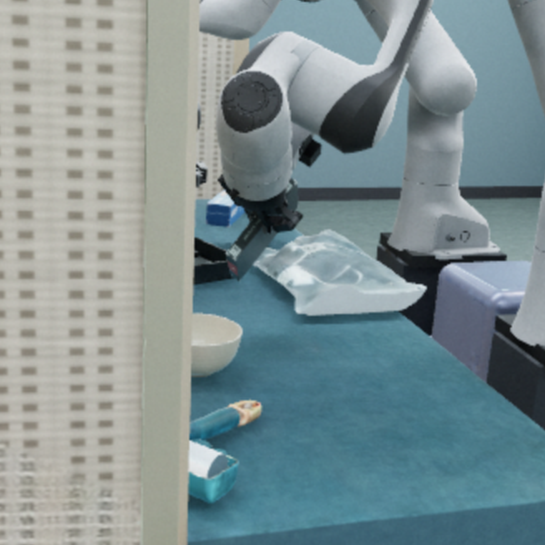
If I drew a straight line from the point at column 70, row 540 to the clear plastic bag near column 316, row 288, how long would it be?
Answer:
roughly 3 ft
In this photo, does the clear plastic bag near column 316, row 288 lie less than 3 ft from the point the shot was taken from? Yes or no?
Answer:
no
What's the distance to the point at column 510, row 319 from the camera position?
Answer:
roughly 5 ft
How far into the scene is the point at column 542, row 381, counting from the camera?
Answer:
roughly 5 ft
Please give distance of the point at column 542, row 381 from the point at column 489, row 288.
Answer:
roughly 1 ft
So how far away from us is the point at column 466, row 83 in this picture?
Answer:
roughly 6 ft
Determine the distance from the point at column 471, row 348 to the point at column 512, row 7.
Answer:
roughly 2 ft
